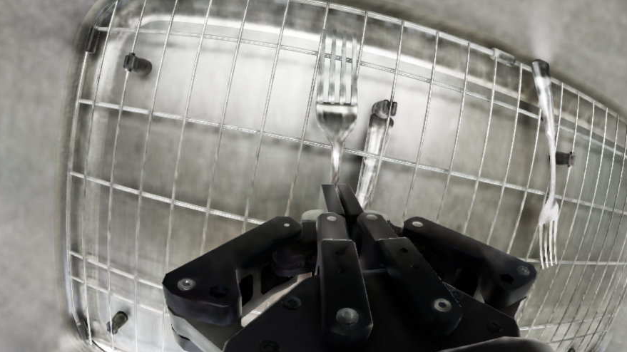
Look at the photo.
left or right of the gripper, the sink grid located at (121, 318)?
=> Left.
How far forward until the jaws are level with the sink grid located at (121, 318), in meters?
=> 0.029 meters.
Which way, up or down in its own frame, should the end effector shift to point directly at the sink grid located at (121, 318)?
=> Down.
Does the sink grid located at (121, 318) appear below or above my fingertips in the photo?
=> Below.
